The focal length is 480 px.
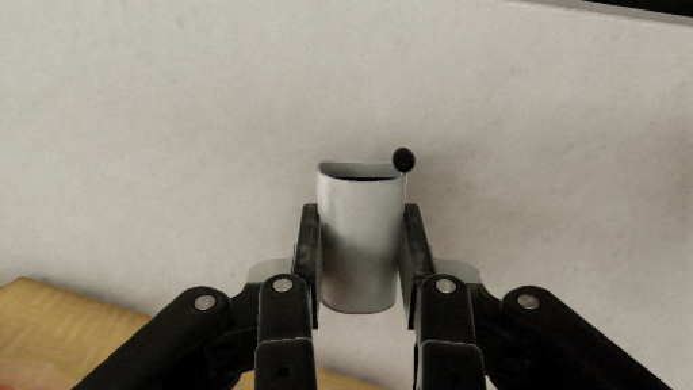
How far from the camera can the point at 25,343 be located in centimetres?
18.3

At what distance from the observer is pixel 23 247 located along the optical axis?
0.208 m

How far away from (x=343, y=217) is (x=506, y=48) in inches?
3.24

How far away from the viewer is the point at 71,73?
168 mm

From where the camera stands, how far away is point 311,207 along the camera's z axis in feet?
0.504

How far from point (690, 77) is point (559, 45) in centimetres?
5.1

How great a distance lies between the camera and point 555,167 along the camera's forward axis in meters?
0.188

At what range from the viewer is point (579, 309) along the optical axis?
0.228m

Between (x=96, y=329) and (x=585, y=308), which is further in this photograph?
(x=585, y=308)

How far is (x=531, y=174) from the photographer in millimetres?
190

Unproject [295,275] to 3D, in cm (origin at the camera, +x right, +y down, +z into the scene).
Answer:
(-1.3, 2.0, 12.2)

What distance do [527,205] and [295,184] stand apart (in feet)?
0.313

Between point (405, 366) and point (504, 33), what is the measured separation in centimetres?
17.0

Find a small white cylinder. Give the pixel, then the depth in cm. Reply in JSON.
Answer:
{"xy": [370, 256], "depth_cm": 15.1}

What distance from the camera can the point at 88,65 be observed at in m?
0.166

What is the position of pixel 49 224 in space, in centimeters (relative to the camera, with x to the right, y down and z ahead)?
(-12.5, 1.2, 20.1)

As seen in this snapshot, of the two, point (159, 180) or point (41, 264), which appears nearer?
point (159, 180)

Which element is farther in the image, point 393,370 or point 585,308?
point 393,370
